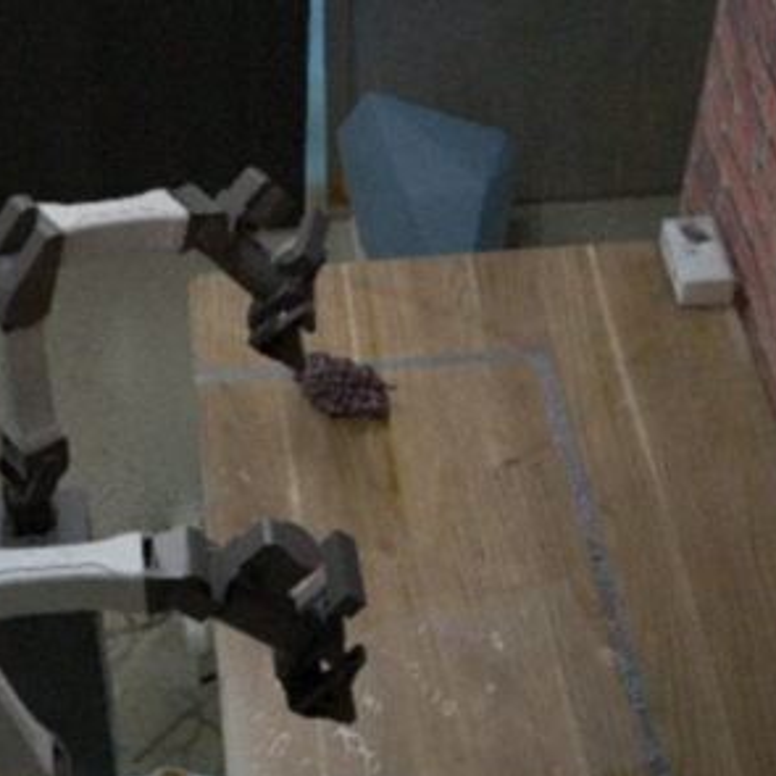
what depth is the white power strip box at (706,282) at around 3.0 metres
